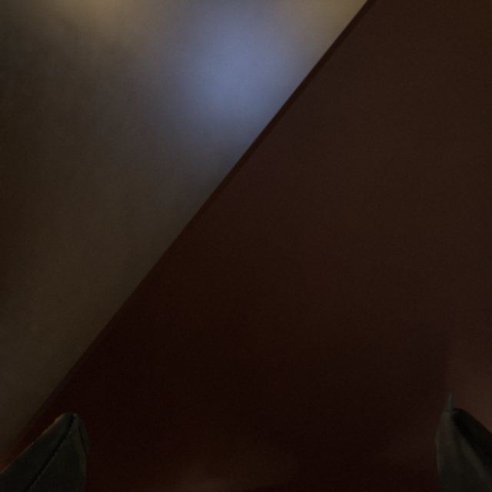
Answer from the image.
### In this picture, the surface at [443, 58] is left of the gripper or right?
Should be right.

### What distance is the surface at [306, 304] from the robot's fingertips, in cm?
My estimate: 8.7 centimeters.

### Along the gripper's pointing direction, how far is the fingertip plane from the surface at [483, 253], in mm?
Close to 84 millimeters.

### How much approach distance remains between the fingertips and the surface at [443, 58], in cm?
12.6 centimeters.

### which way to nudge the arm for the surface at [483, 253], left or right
Right, that's it.

